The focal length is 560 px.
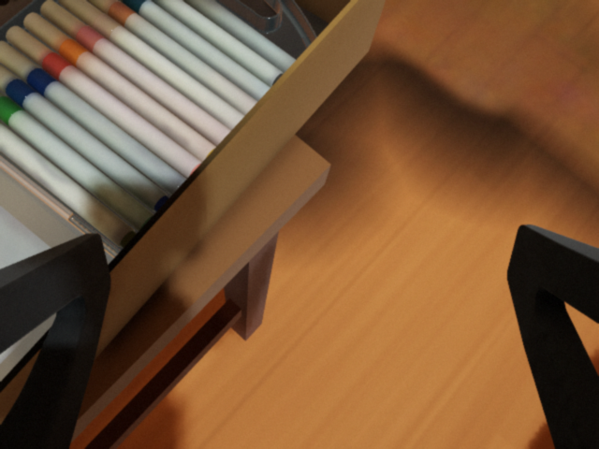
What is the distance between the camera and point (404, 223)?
78.7 centimetres

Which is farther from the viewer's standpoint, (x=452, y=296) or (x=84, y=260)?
(x=452, y=296)

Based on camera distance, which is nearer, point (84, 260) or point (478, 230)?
point (84, 260)

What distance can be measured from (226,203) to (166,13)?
0.367 feet

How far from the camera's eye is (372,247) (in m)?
0.770

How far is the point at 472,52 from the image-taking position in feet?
2.961

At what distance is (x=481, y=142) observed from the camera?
0.845 m

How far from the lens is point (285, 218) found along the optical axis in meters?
0.297

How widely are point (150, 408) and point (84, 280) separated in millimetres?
449

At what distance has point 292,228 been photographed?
76.8 centimetres

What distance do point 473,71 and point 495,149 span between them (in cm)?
13.9

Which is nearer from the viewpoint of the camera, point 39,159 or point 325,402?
point 39,159

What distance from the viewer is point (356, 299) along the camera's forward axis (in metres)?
0.742

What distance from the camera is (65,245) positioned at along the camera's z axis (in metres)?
0.109

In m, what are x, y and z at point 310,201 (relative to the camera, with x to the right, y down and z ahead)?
(0.015, -0.032, 0.785)

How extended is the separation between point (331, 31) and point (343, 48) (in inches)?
1.31

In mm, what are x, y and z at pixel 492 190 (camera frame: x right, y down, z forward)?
(282, -50, 819)

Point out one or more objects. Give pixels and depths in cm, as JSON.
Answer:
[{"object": "white marker", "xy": [155, 137], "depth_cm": 27.1}]
